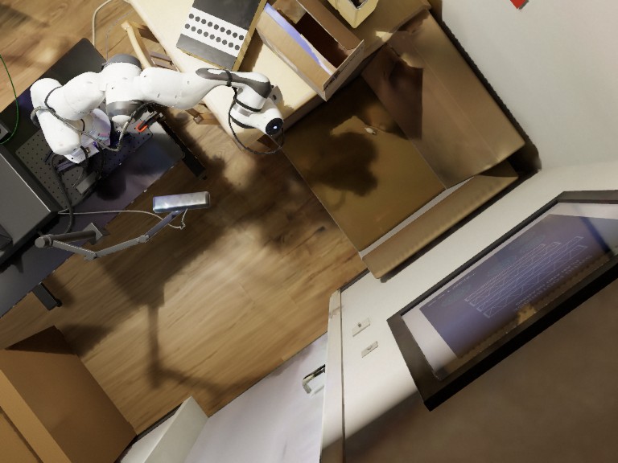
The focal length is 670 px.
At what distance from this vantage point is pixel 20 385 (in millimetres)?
2803

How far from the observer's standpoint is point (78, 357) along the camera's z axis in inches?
133.16

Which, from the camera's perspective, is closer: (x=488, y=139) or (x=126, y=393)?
(x=488, y=139)

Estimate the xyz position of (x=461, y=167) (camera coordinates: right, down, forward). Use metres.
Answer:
(0.610, -0.256, 2.663)

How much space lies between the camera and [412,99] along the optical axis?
8.671 feet

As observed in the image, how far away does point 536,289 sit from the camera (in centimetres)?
134.9

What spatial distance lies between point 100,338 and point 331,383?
2.016 meters

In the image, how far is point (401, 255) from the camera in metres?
2.644

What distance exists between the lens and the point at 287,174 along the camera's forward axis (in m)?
3.349

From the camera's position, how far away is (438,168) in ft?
9.213

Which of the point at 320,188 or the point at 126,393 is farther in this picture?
the point at 126,393

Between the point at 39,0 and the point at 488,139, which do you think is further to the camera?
the point at 39,0

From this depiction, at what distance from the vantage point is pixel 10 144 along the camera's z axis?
2.604m

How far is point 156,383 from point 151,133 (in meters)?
1.469

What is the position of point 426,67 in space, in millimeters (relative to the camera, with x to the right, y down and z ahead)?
(434, -607, 2466)

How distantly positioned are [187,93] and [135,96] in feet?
0.499

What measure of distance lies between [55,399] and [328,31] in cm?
199.9
